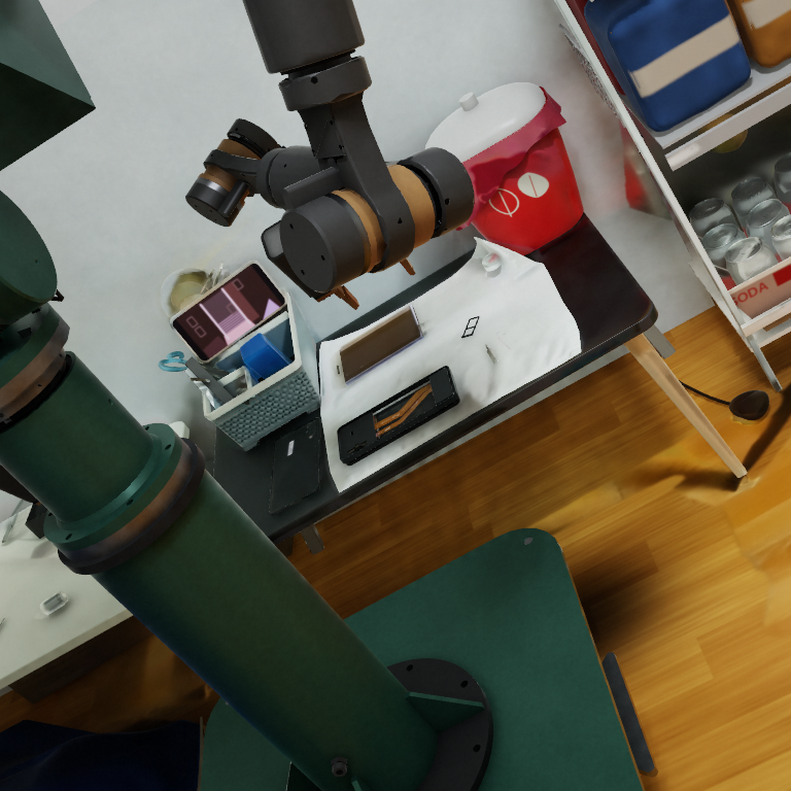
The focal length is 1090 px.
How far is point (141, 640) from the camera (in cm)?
203.2
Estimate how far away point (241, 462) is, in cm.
161.6
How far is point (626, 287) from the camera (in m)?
1.429
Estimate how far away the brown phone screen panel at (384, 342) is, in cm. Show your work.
Physical size: about 13.4 cm
Edges: (343, 368), (418, 321)
Apparent size = sqrt((418 - 343)^2 + (368 - 321)^2) = 89 px
Depth = focal length * physical size / apparent size = 1090 * 13.4 / 89 = 164.1 cm
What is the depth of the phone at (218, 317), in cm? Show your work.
Physical size: about 17.0 cm
Edges: (184, 343), (272, 279)
Apparent size = sqrt((272 - 184)^2 + (343 - 279)^2) = 109 px
Depth = focal length * physical size / apparent size = 1090 * 17.0 / 109 = 170.0 cm
